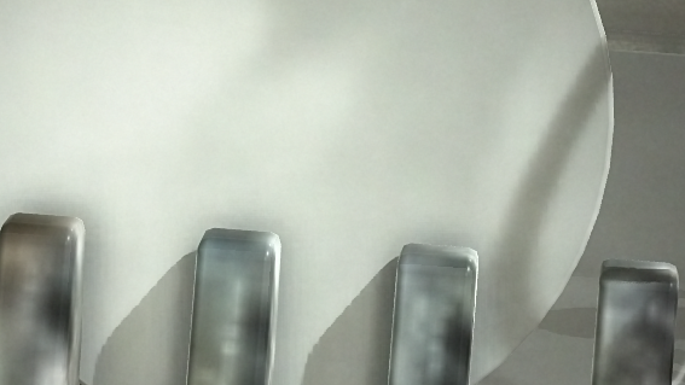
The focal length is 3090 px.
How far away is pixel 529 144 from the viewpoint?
23.36 inches

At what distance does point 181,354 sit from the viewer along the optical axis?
604 millimetres

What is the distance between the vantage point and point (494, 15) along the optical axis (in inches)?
23.34

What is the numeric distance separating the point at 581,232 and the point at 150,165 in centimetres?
8.5

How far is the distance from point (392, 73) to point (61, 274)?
2.93 inches

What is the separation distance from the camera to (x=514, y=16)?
592 mm

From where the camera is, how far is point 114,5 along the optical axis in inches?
23.70

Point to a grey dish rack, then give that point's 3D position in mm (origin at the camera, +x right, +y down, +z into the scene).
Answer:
(34,280), at (-59, 17, 588)

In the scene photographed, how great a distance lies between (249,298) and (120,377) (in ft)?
0.120

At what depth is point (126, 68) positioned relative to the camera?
23.71 inches

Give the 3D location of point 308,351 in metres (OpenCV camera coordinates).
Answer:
(-0.007, 0.031, 0.601)

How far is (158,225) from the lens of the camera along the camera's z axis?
603mm

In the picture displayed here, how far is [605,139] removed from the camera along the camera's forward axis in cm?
59.1

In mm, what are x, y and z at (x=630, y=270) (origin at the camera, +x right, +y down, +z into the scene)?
(54, 15, 582)

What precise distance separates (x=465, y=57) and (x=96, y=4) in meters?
0.073
